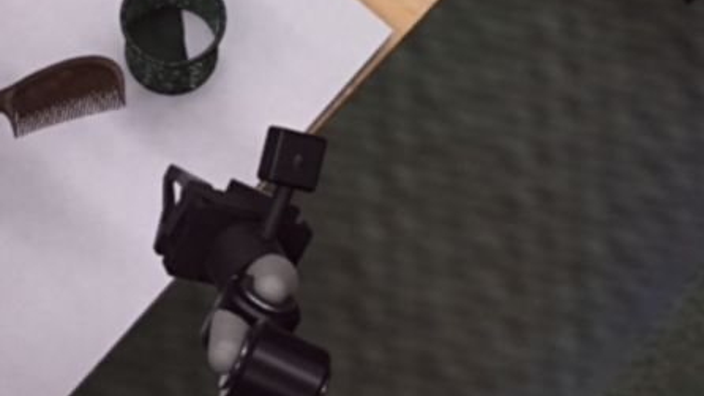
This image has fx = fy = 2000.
Input: I want to know how far the brown comb at (40, 90) is from the camera. Tell me briefly.
Output: It's 5.4 feet away.
Input: The spot at pixel (299, 384) vs the spot at pixel (142, 223): is the first one farther from the camera?
Output: no
Input: Tell me how far into the scene the black mesh cup at (157, 40) sits, measured from the camera. Tell me briefly.
Output: I'd say 5.9 feet.
Input: Is the spot at pixel (351, 52) in excess of 13 feet from the lens?
Output: no
Input: Need depth of the spot at pixel (49, 44) from the camera. Tell me briefly.
Output: Somewhere near 5.9 feet.
Input: I'd like the distance from the camera to the spot at pixel (169, 54). Tell me briefly.
Output: It's about 5.9 feet away.
Input: I want to know how far the spot at pixel (49, 44) is from the black mesh cup at (157, 40). Tell me briefly.
Output: Best guess: 0.3 feet.
